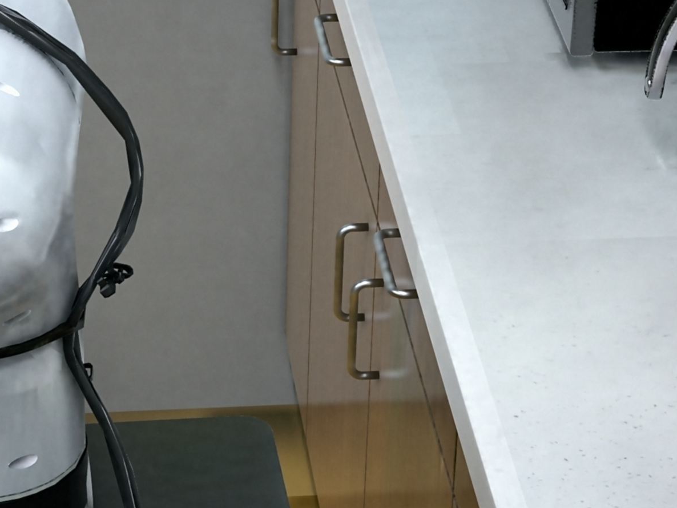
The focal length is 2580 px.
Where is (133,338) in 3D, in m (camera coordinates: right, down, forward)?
(-0.256, 0.106, 3.214)

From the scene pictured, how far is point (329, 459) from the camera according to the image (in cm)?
280.6

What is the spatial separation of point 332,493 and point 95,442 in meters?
1.087

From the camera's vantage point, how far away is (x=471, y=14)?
2296 millimetres

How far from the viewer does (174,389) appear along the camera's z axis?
326.0 centimetres

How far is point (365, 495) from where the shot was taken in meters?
2.526

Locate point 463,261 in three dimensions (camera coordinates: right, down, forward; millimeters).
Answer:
(93, 5, 1922)

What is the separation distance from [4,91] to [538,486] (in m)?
0.582

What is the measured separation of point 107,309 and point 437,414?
117.7cm

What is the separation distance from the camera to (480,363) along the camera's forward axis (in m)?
1.801

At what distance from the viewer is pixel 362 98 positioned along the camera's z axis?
221.8cm

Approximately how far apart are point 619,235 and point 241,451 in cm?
39.7

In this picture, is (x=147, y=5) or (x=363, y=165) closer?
(x=363, y=165)

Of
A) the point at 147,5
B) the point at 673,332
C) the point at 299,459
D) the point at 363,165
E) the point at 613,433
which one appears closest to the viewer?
the point at 613,433

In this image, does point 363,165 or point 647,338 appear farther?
point 363,165

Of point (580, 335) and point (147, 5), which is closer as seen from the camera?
point (580, 335)

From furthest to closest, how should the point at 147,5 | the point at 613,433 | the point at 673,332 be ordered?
the point at 147,5 > the point at 673,332 > the point at 613,433

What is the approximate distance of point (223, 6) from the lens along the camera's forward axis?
299.9 centimetres

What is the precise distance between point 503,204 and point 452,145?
0.102 meters

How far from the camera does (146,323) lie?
3.205 meters

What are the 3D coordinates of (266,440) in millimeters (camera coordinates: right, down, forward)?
(-48, 126, 1733)

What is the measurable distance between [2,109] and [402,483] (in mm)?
1120

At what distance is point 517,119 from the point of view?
2.124 m
